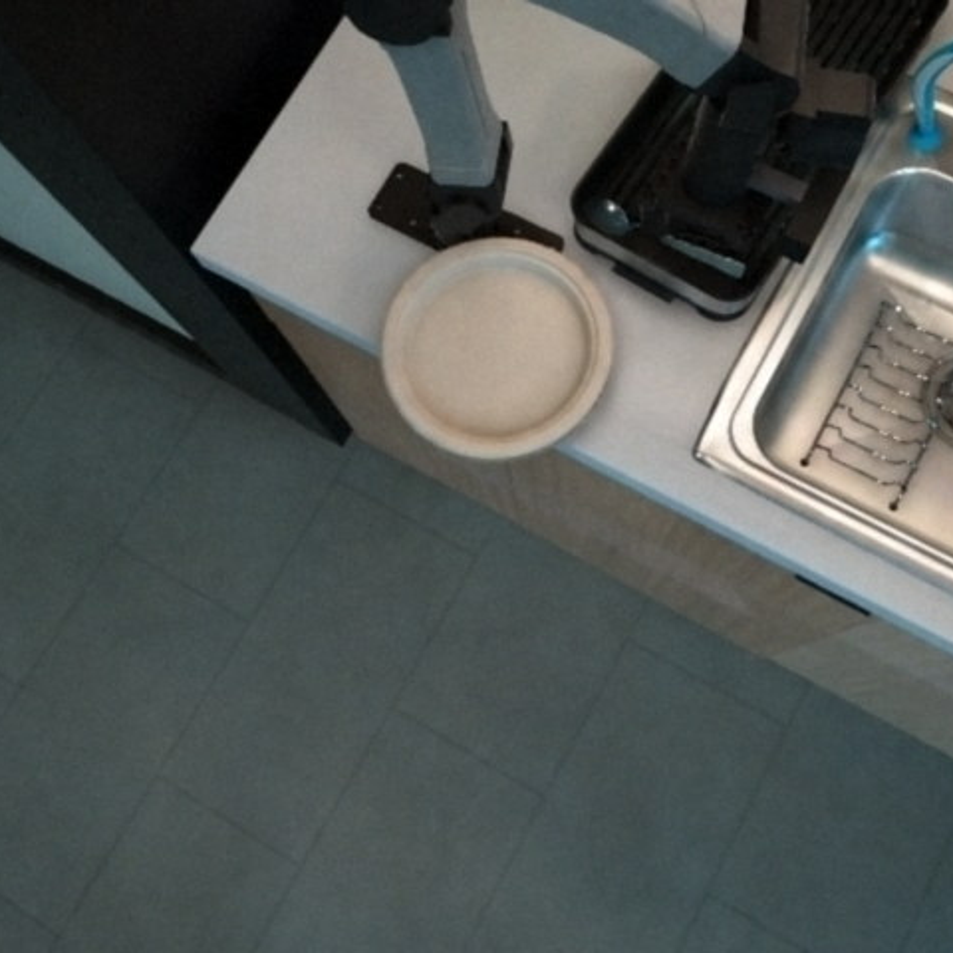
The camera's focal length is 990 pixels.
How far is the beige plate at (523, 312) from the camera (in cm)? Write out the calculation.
True span ~ 22.2 cm
Edge pixels: (379, 348), (613, 348)
Apparent span = 613 - 379 = 234 px
Depth = focal length * true span / apparent span = 990 * 22.2 / 234 = 93.9 cm
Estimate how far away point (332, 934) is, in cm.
166.6
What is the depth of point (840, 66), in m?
1.006
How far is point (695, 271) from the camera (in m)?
0.964
